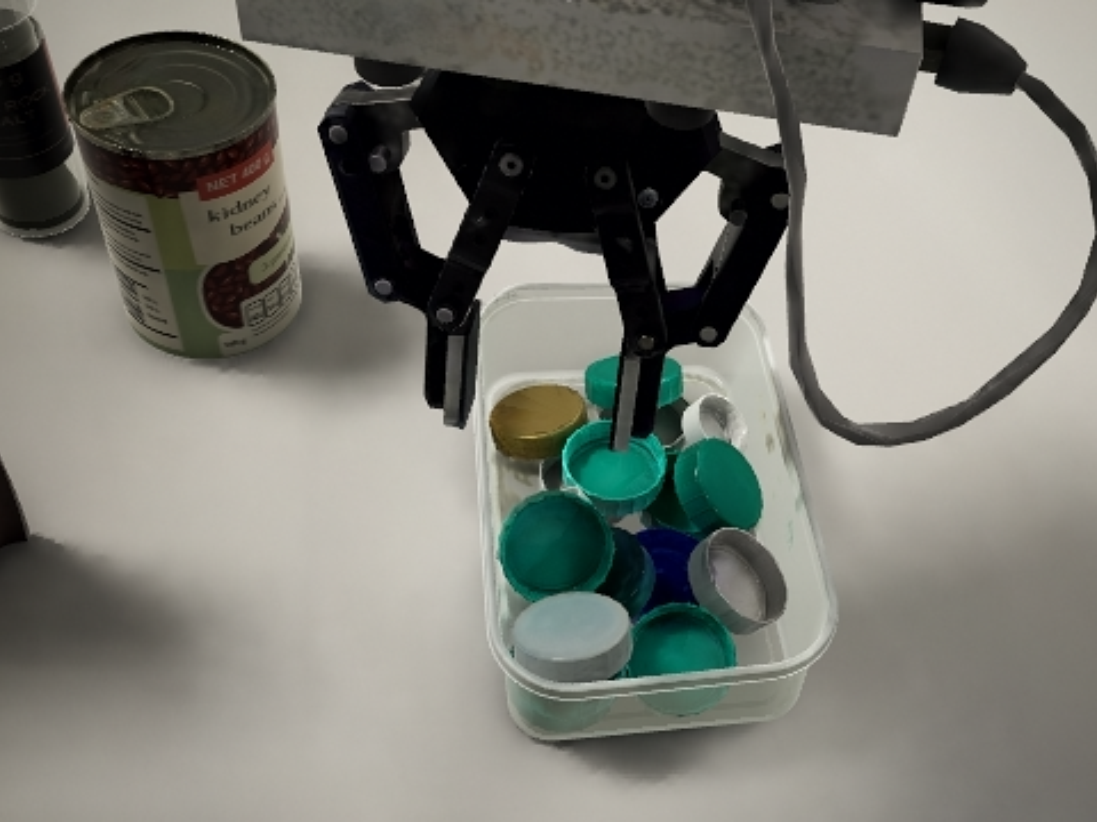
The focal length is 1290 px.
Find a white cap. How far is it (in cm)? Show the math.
Position in the image: (570, 649)
Opposite edges: (511, 638), (633, 638)
Size in pixels = 633 − 511 = 122 px
Actual size ≈ 4.0 cm
Distance = focal length × actual size ÷ size in pixels = 1290 × 4.0 ÷ 122 = 42.3 cm
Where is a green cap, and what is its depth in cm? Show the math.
Position in the image: (542, 535)
Opposite edges: (498, 553), (612, 535)
Size in pixels = √((612 − 498)² + (553 − 535)²) = 115 px
Actual size ≈ 4.0 cm
Distance = focal length × actual size ÷ size in pixels = 1290 × 4.0 ÷ 115 = 44.9 cm
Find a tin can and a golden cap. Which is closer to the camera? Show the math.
Tin can: pixel (193, 149), depth ≈ 46.0 cm
Golden cap: pixel (540, 425), depth ≈ 51.0 cm
Compare the depths: 46.0 < 51.0
Answer: tin can
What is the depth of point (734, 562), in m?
0.49
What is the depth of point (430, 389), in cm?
40.6
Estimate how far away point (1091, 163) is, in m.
0.25
